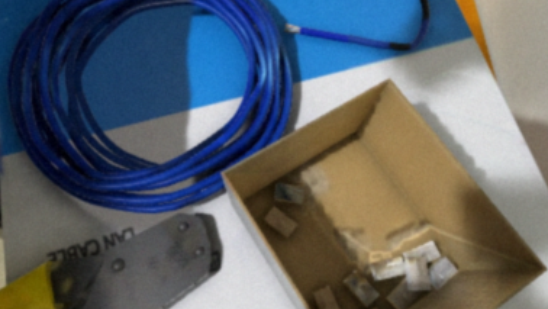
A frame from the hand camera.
Q1. Does pixel (424, 39) or the small cardboard box near (370, 170) sit farther from the camera?
A1. Pixel (424, 39)

Q2. Do you think pixel (367, 258) or pixel (460, 112) is closer to the camera?
A2. Pixel (367, 258)

Q3. The small cardboard box near (370, 170) is how far from pixel (521, 193)?
A3. ~112 mm

Q4. Is pixel (171, 279) nearer than 300 mm to the camera or not?
A4. Yes

Q5. Give me the depth of the small pinkish-brown block near (284, 224).
A5. ~246 mm

Q6. Work out how far the blue cable coil near (108, 189) is from the camera's viewpoint.
A6. ~238 mm

Q7. Is the distance from the camera to pixel (457, 286) smaller than the distance from the camera to pixel (511, 218)?
A7. Yes

